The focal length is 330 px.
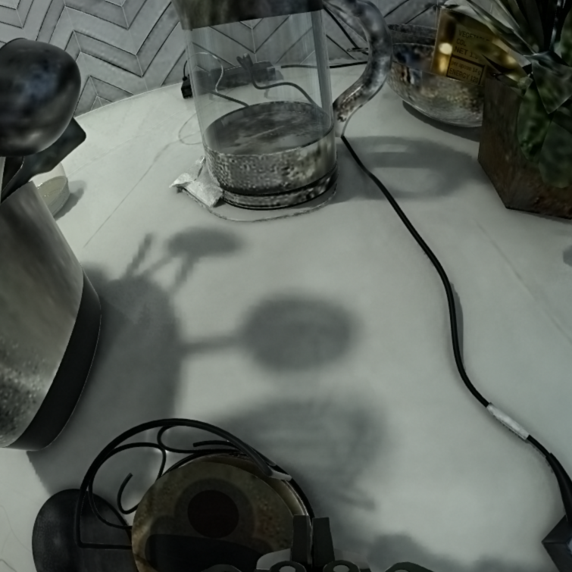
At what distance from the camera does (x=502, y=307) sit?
25.0 cm

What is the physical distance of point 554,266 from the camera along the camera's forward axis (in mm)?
273

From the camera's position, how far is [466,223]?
12.51 inches

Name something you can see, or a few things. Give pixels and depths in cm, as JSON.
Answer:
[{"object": "tall clear pitcher", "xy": [279, 143], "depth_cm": 29.4}, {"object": "potted plant", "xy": [527, 126], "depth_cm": 21.7}, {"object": "silver utensil holder", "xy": [40, 325], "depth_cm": 19.4}, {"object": "ladle", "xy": [16, 123], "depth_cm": 10.8}]

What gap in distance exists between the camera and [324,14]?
2.019ft

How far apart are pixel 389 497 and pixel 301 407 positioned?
3.43 inches

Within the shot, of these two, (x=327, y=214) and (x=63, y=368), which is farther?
(x=327, y=214)

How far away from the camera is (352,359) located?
0.238m

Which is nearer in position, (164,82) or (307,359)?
(307,359)

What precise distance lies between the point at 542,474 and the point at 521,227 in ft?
0.877

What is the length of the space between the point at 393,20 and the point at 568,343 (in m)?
0.812

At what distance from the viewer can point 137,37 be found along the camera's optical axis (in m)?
0.627

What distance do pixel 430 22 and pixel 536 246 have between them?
702mm

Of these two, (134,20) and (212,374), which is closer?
(212,374)

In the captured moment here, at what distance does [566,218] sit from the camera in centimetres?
31.6

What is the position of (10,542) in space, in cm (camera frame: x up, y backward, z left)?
(-21.2, -15.6, 25.2)

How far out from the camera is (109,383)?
0.246m

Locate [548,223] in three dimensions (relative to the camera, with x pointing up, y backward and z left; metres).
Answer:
(0.088, -0.313, -0.318)
